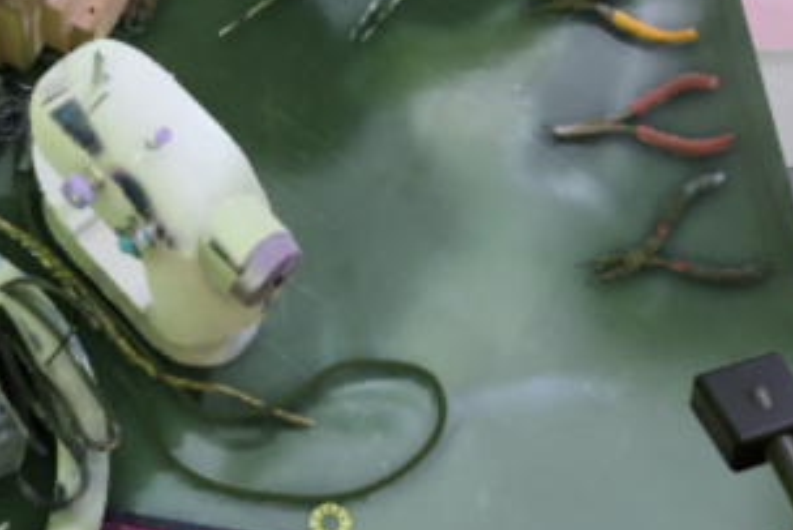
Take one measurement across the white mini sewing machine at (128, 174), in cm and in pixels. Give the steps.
Physical size ≈ 16.9 cm
Edge pixels: (42, 80), (261, 318)
Size in the image = √((261 - 42)² + (318 - 80)²) = 323 px
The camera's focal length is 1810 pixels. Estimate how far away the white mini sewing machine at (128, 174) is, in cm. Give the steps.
Distance = focal length × physical size / size in the image = 1810 × 16.9 / 323 = 94.7 cm
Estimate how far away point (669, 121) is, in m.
1.109
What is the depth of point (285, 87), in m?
1.108
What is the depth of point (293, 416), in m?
1.018
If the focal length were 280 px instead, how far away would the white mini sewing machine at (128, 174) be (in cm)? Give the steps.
Distance = focal length × physical size / size in the image = 280 × 16.9 / 323 = 14.7 cm
